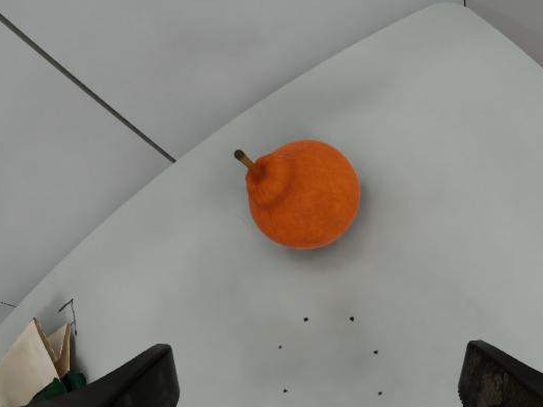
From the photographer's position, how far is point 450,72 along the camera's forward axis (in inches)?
11.52

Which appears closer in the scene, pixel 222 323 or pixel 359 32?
pixel 222 323

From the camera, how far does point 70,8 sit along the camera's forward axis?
0.791ft

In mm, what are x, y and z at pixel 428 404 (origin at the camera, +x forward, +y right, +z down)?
(202, 105, 135)

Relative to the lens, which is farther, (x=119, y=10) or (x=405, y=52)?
(x=405, y=52)

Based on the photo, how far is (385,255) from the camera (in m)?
0.257

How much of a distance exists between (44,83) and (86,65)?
0.044 meters

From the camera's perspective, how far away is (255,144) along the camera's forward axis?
354 mm

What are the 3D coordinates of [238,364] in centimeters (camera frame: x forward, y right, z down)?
(27.5, -2.9, 13.1)

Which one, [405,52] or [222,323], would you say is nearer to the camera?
[222,323]

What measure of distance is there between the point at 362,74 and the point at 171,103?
19.1 cm

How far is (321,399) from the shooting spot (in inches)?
9.30

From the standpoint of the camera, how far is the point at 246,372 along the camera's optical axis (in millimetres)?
270

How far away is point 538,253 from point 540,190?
0.051m

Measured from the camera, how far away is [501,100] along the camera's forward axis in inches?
10.25

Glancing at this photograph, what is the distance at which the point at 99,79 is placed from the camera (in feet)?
0.983

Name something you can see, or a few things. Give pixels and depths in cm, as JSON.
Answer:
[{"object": "orange", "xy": [291, 187], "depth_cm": 23.0}]

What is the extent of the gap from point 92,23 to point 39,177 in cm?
18.3
